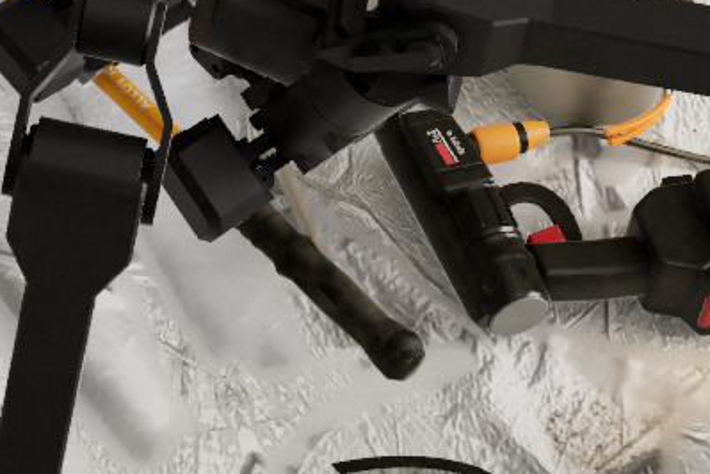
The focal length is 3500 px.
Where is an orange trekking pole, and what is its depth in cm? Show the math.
Position in the image: (355, 303)
Endpoints: (317, 308), (348, 275)
Apparent size = sqrt((348 - 317)^2 + (308 - 275)^2) = 45 px
Actual size: about 2.7 cm
Depth = focal length * actual size / apparent size = 3500 * 2.7 / 45 = 210.0 cm
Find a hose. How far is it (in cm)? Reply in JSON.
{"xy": [677, 155], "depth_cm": 240.8}
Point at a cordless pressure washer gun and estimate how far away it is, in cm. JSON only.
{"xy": [484, 268], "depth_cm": 227.8}
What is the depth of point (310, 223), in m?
2.324
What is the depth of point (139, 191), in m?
1.847
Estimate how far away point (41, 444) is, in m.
1.924
